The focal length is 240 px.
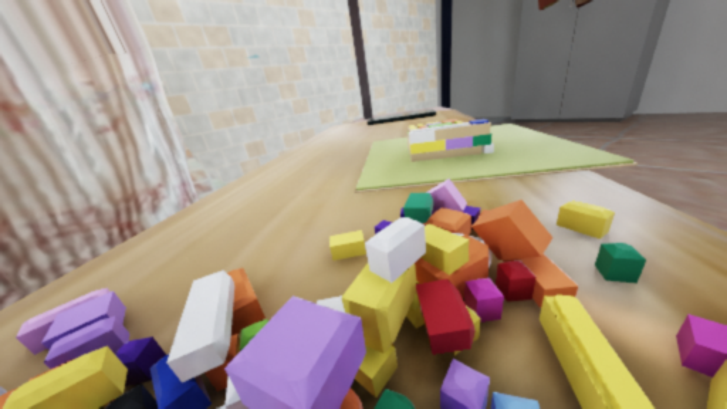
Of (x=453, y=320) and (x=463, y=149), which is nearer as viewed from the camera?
(x=453, y=320)

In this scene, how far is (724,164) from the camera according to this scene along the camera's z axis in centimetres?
114.1

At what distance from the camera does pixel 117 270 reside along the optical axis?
0.14 m

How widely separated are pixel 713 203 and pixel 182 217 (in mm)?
1588

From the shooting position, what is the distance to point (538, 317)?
0.243 ft

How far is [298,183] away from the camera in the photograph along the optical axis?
236 millimetres

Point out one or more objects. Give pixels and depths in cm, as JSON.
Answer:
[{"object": "long yellow brick", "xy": [570, 333], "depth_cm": 5.8}, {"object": "yellow toy brick", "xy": [351, 246], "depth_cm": 11.3}, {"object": "green toy brick", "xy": [621, 260], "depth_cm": 7.8}, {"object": "lilac toy brick", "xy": [318, 369], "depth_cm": 3.5}, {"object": "orange toy brick", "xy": [524, 233], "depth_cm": 7.6}, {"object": "white brick", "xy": [195, 351], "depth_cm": 5.9}]

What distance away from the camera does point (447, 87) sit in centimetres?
88.3

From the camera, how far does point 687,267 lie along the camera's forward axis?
82mm

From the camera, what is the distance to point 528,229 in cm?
7.7

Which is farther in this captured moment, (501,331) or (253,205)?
(253,205)

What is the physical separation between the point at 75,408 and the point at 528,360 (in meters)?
0.11

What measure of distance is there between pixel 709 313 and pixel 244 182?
31.3 cm

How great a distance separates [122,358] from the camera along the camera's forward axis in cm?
7.0

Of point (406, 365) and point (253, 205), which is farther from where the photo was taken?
point (253, 205)

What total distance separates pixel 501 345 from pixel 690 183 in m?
1.67

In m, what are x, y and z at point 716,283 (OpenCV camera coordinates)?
(0.110, 0.025, 0.076)

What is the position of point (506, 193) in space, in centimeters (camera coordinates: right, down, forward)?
(9.0, -0.7, 15.1)
